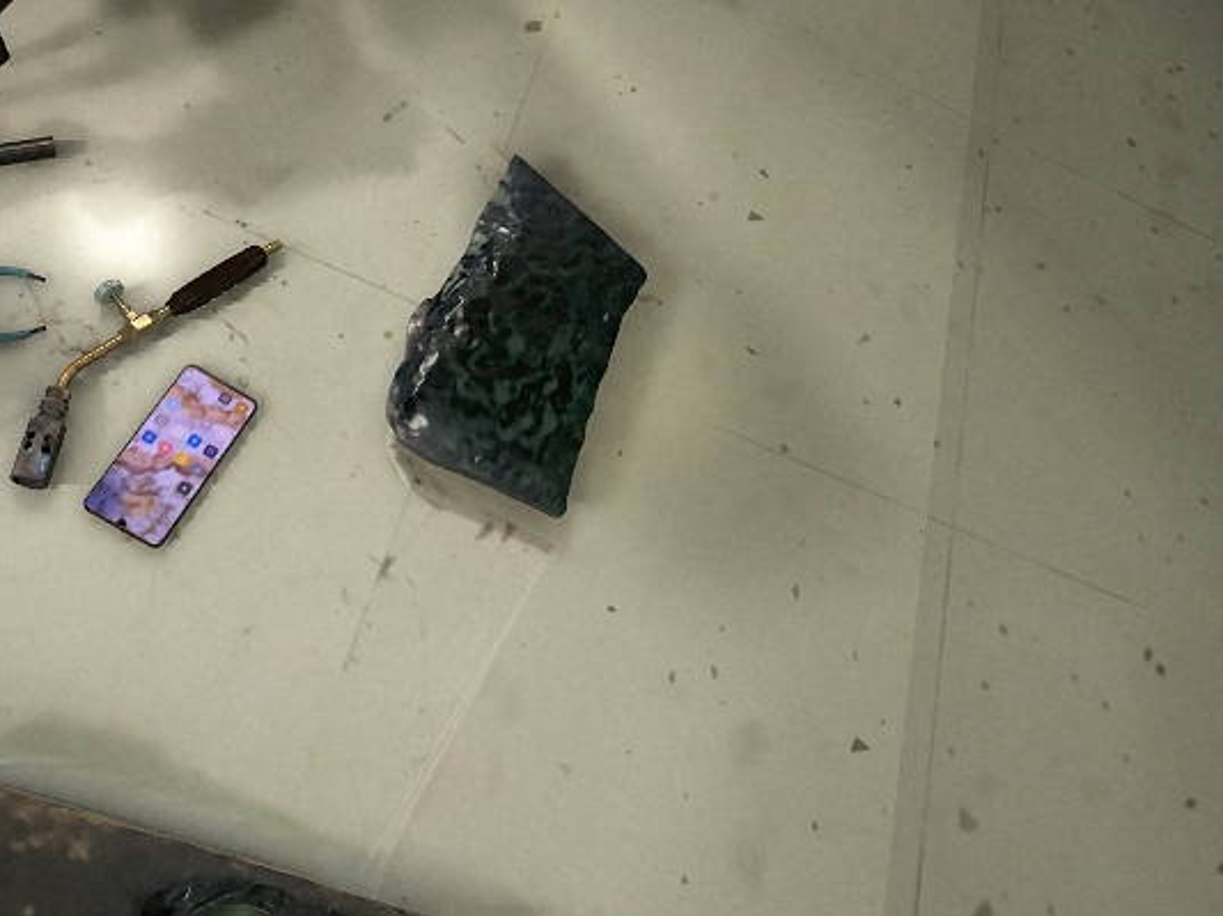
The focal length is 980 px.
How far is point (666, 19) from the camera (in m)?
1.245
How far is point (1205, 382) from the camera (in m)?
1.296
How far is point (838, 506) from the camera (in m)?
1.062
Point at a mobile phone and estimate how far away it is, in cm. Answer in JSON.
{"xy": [193, 416], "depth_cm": 88.4}
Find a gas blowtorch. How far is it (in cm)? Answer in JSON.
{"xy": [44, 462], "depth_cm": 81.6}
